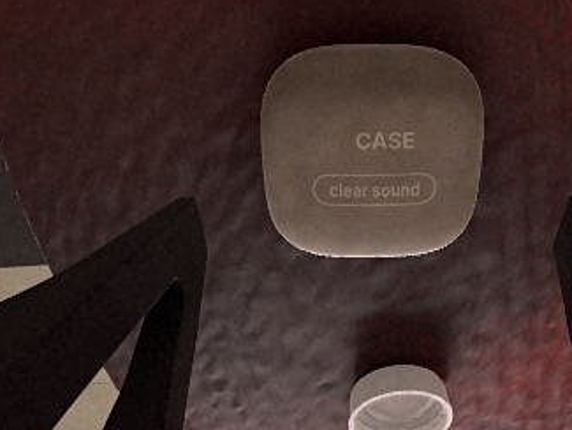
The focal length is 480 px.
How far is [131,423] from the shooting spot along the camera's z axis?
0.07 meters

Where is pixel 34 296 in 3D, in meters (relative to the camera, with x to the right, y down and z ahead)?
(-0.028, 0.010, 0.049)

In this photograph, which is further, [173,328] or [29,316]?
[173,328]

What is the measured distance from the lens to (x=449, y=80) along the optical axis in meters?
0.09

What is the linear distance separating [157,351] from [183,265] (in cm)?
1.5

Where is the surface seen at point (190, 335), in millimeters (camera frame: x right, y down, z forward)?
(-17, 22, 83)

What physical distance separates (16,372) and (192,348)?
0.155ft

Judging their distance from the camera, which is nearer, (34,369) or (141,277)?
(34,369)

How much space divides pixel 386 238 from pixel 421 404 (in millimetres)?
89

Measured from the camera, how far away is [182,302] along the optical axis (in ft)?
0.26

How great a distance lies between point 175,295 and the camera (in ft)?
0.26

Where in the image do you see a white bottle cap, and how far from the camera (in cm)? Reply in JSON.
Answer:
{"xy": [395, 409], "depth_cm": 16.4}

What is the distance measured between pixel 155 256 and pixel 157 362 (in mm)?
20

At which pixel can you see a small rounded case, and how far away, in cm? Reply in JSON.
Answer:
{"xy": [356, 118], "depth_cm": 9.3}

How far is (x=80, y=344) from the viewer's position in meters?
0.05

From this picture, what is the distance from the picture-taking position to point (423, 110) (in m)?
0.09

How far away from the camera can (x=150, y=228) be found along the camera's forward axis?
7.0 centimetres

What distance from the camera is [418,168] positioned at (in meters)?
0.10
